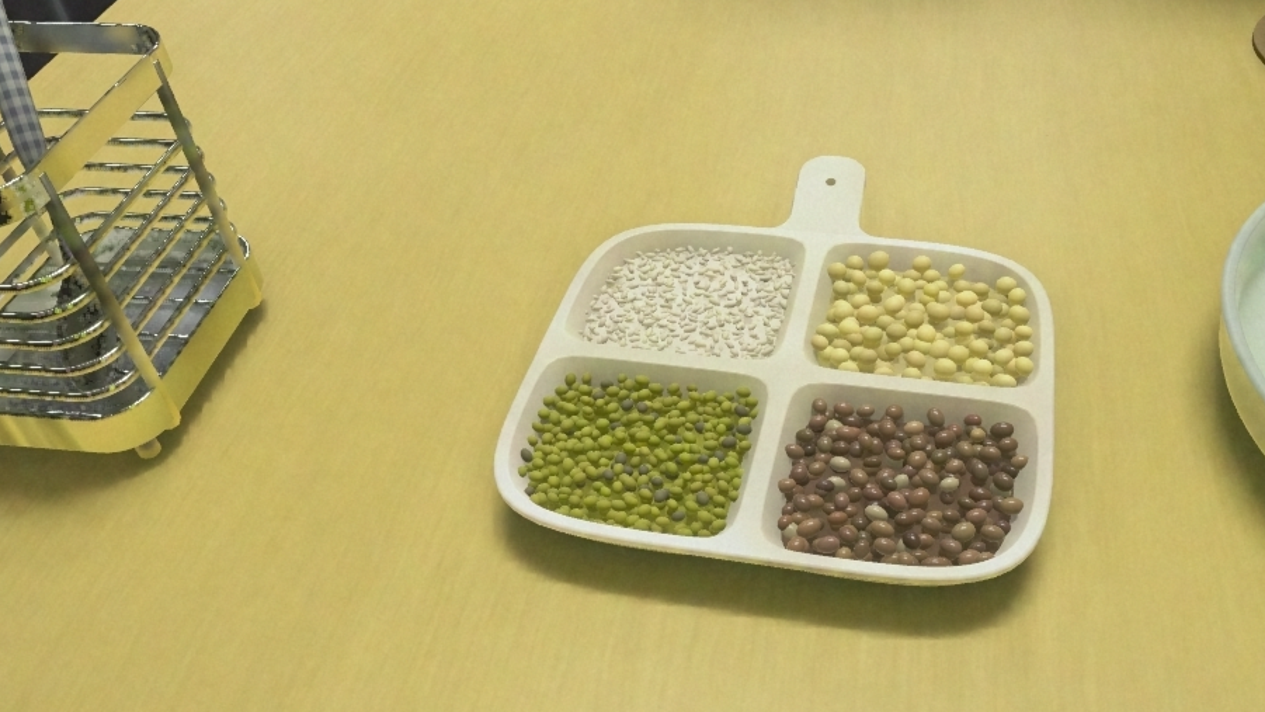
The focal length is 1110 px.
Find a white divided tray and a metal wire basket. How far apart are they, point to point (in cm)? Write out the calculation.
White divided tray: at (778, 378), depth ≈ 34.3 cm
Metal wire basket: at (202, 295), depth ≈ 40.2 cm
Offset across the image ≈ 20.8 cm
Depth offset = 40.2 - 34.3 = 5.9 cm
Total distance = sqrt(offset across the image^2 + depth offset^2) = sqrt(20.8^2 + 5.9^2) = 21.6 cm
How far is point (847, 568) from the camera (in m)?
0.29
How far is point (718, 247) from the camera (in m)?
0.40
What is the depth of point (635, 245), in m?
0.40
